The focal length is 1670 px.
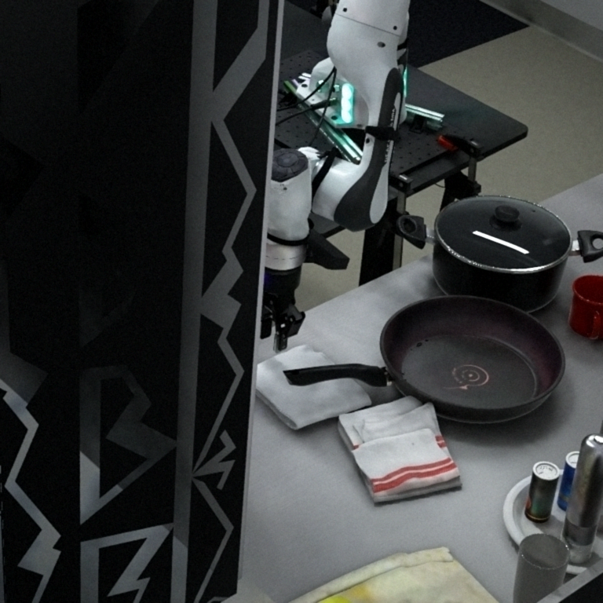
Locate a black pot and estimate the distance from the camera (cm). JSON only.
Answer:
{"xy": [484, 285], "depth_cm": 291.6}

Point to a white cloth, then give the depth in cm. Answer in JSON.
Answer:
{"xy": [412, 464], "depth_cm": 258.6}

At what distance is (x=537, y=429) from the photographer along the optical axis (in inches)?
106.99

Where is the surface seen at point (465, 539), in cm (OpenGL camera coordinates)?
(24.7, -35.6, -249.6)

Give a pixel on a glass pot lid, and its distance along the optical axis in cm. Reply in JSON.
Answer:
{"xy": [509, 241], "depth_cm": 293.6}

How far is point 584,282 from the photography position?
2951 millimetres

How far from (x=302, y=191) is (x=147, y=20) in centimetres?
133.9

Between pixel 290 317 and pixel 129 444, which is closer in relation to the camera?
pixel 129 444

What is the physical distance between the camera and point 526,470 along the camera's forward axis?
103.66 inches

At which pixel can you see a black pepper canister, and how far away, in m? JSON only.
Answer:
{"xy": [544, 496], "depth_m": 2.499}

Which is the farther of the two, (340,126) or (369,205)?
(340,126)

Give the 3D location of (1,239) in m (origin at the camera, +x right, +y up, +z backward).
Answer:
(-0.328, 0.068, -1.820)

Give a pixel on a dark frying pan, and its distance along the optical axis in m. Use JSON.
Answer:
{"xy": [473, 356], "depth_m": 2.861}

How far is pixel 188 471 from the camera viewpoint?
168.5cm

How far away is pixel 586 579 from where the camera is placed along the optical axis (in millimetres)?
2306

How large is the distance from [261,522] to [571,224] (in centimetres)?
105.9

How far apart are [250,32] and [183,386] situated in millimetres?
446

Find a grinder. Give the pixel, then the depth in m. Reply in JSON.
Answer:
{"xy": [582, 550], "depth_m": 2.453}

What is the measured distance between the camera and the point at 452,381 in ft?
9.185

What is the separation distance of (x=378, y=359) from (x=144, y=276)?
59.20 inches

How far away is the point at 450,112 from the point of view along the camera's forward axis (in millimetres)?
3322

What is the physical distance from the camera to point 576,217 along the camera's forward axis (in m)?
3.256

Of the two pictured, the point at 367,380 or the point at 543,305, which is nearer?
the point at 367,380
